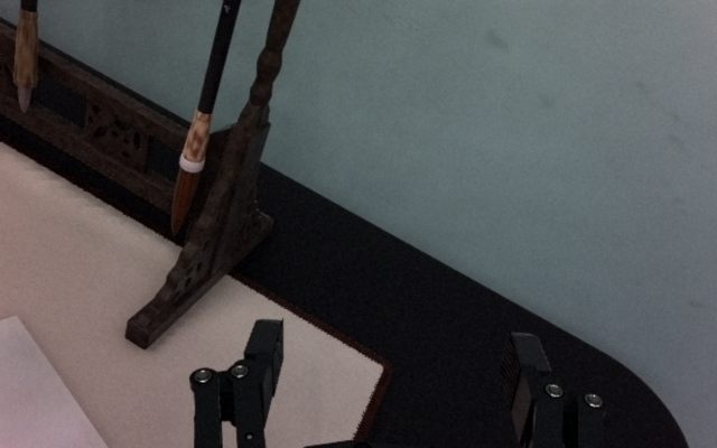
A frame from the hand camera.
The direct distance between the dark brown wooden brush rack at (233, 170) and the surface at (533, 282) works out to 12.4 inches.
Of the black hanging brush at (25, 71) and the surface at (596, 123), the camera is closer to the black hanging brush at (25, 71).
In this image, the surface at (533, 282) is behind the dark brown wooden brush rack at (233, 170) by roughly 7.8 inches.
